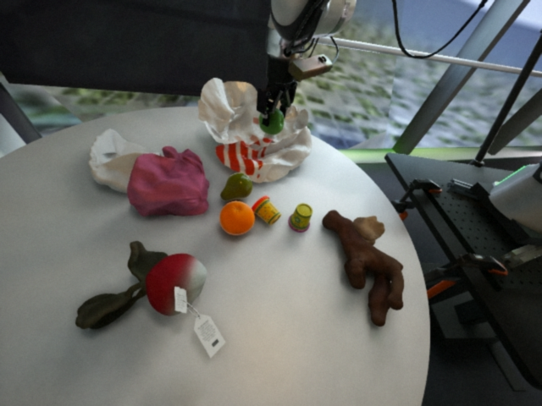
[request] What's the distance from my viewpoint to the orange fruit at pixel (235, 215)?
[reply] about 40.6 centimeters
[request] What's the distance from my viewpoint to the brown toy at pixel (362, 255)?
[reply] about 40.1 centimeters
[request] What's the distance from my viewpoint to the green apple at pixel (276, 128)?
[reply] about 61.9 centimeters
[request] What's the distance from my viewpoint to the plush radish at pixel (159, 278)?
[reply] about 27.8 centimeters
